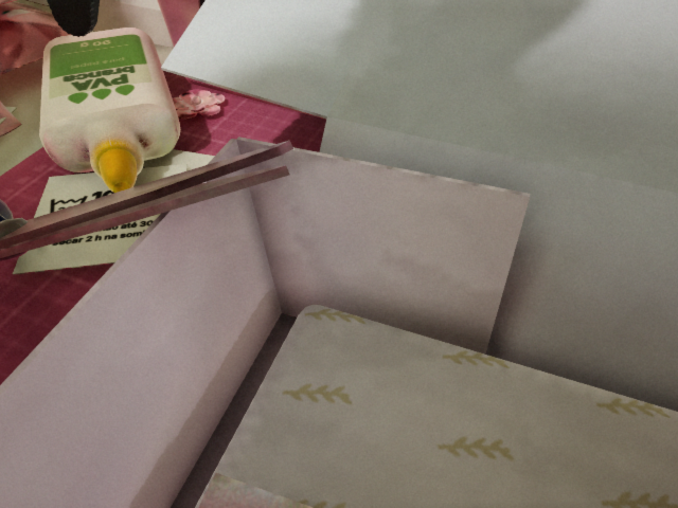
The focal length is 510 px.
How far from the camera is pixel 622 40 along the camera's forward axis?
174mm

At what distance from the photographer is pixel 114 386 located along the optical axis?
4.10 inches

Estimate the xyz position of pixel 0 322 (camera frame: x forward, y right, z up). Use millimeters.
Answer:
(180, -117, -24)

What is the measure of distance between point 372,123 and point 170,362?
10.0 centimetres

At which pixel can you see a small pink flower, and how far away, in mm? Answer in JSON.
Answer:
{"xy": [199, 97], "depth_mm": 279}

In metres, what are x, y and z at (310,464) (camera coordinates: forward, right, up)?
(0.119, -0.006, -0.049)

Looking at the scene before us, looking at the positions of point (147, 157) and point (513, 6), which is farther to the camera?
point (147, 157)

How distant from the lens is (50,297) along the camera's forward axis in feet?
0.62

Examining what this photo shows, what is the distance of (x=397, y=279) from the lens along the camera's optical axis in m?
0.15

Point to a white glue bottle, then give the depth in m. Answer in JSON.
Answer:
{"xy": [134, 101], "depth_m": 0.228}

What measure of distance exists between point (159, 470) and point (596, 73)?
0.582 feet

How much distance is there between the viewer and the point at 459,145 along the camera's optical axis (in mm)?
164

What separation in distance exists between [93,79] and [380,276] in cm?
18.0

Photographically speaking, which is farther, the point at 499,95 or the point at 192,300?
the point at 499,95

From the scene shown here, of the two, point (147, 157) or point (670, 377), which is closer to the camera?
point (670, 377)

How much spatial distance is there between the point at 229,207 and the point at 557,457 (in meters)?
0.10

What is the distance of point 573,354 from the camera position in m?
0.16

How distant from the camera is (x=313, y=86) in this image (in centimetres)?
18.1

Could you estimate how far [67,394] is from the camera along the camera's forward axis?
0.09m
